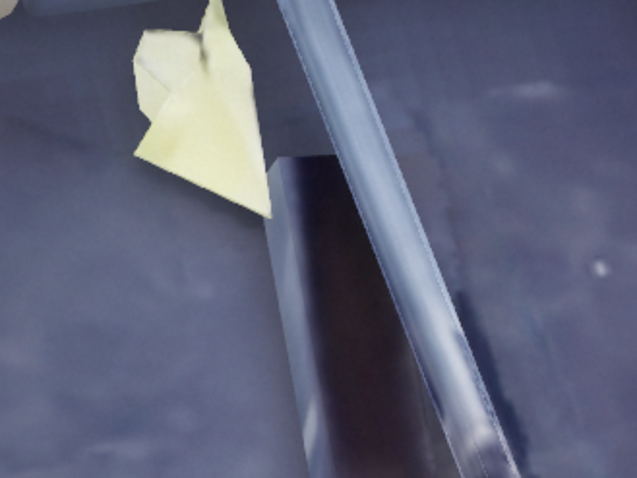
Operator: What's the camera depth reading for the yellow scrap seen at (175, 78)?
Robot: 21.6 inches
Operator: i need the depth for the point at (332, 446)
Robot: 21.1 inches
Operator: Along the viewing direction, how far away is the point at (374, 246)?
Robot: 20.6 inches
Operator: i need the depth for the point at (59, 8)
Robot: 21.8 inches
Operator: Depth of the point at (345, 57) from the viewer?
Robot: 20.8 inches
Operator: Find the distance between the point at (341, 208) and the camera.
Robot: 21.5 inches
Operator: From the camera, how far is the point at (212, 37)?
Robot: 21.8 inches
